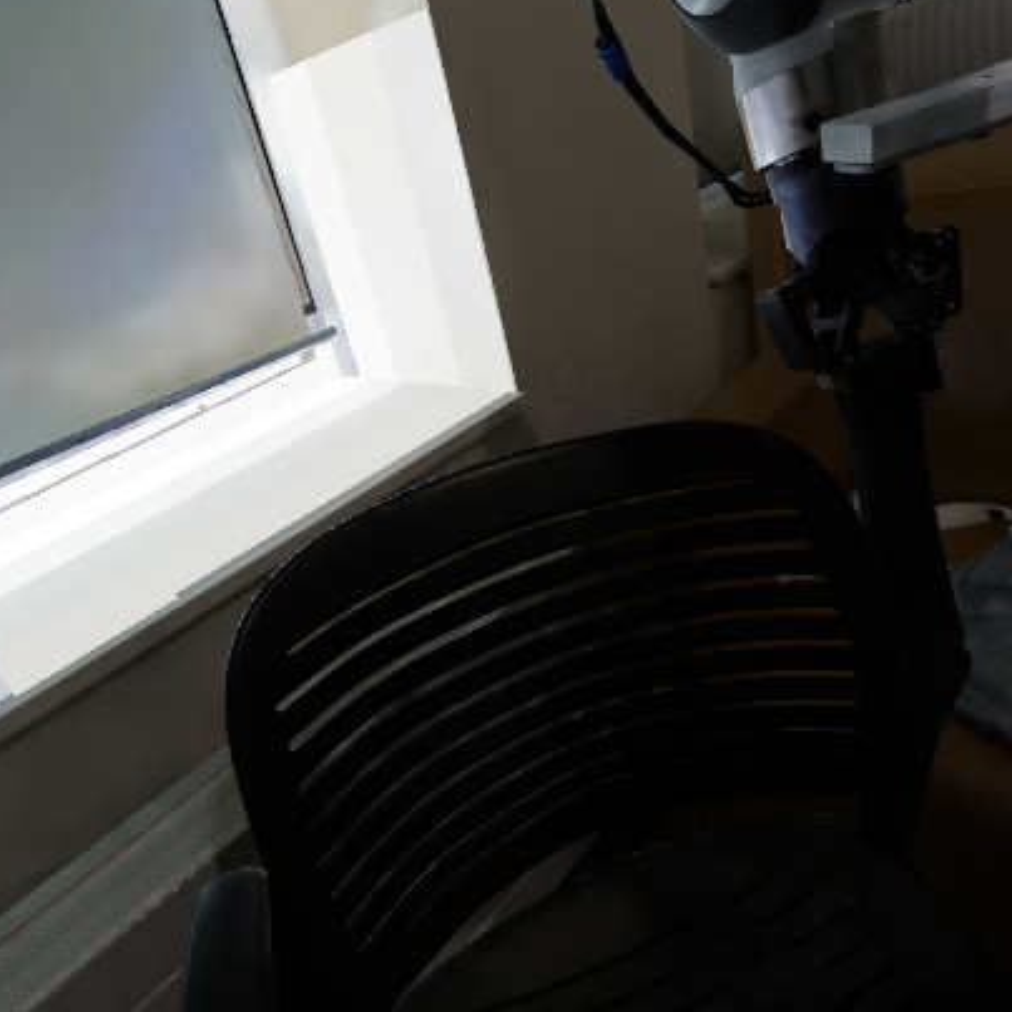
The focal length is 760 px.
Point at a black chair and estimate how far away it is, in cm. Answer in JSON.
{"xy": [915, 691], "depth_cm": 56.3}
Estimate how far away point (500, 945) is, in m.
0.666
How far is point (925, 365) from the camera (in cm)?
51.4
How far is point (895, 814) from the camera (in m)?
0.632
